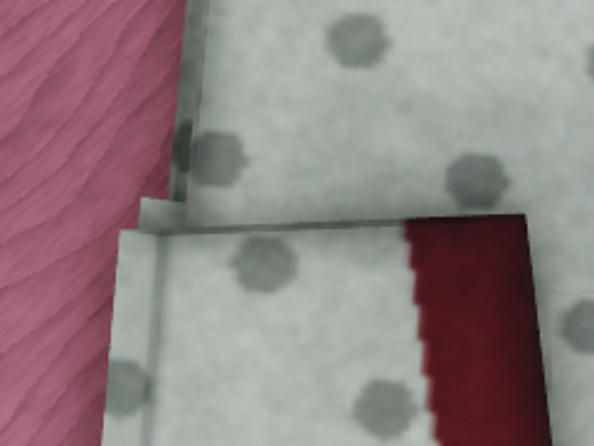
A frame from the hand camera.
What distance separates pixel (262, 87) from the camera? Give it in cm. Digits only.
21.8
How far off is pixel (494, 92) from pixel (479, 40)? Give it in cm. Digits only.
0.8
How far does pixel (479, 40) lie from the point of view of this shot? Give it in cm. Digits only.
21.5
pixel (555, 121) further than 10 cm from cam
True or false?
true
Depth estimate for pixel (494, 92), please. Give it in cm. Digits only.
21.5
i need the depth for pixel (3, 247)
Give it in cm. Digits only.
22.8
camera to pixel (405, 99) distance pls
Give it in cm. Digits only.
21.6
